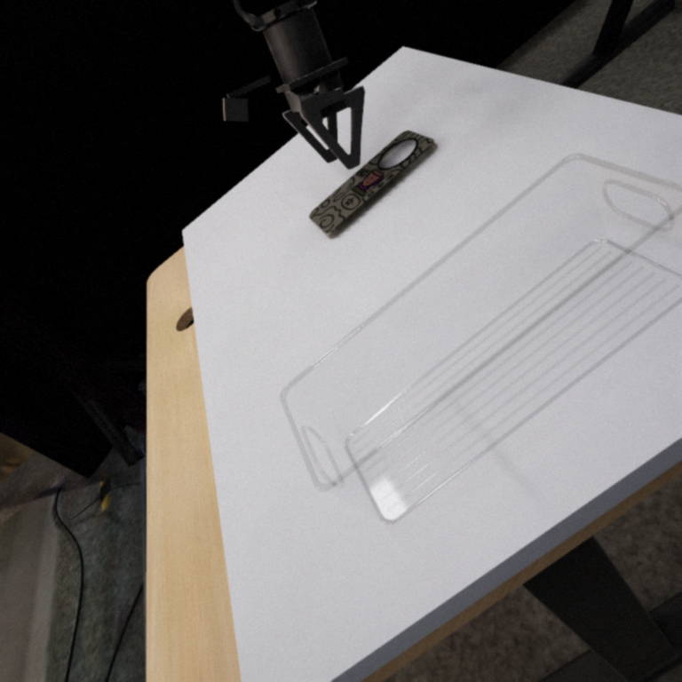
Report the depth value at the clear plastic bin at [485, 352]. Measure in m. 0.38
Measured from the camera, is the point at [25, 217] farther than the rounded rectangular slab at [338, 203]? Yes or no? Yes
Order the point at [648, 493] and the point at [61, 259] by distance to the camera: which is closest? point at [648, 493]
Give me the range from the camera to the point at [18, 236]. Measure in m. 1.52
